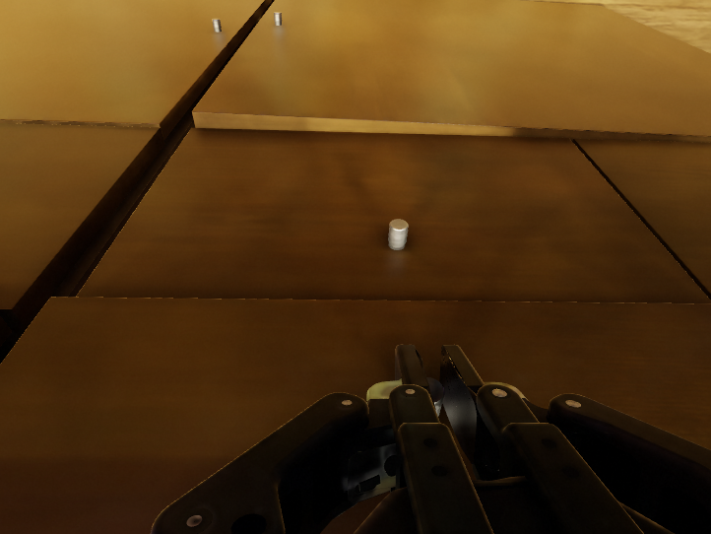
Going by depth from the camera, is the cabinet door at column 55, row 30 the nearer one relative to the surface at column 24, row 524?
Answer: No
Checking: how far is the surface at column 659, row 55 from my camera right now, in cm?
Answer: Around 61.9 cm.
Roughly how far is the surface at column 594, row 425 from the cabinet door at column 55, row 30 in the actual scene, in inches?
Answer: Roughly 32.0 in in a straight line.
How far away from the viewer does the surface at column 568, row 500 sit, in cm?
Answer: 7.4 cm from the camera.
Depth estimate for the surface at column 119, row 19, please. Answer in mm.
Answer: About 688 mm from the camera.
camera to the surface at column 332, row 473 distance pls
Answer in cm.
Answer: The camera is 11.4 cm from the surface at column 332, row 473.
